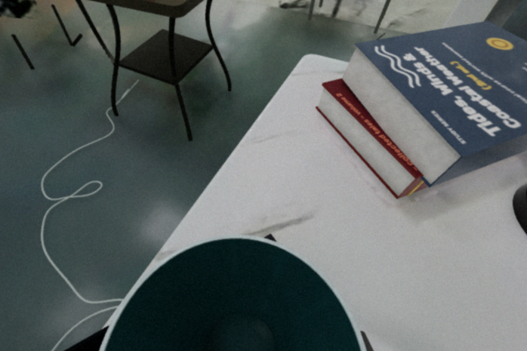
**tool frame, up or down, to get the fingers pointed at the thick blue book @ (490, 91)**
up

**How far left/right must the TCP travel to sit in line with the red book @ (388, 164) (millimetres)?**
right by 168 mm

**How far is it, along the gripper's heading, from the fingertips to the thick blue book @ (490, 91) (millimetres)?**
~213 mm

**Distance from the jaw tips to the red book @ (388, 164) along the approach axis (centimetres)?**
~19.5 cm

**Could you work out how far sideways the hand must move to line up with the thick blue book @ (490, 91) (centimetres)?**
right by 26.7 cm

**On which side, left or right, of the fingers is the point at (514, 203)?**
right

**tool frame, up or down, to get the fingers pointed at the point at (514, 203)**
down

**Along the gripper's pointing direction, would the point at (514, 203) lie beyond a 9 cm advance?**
yes

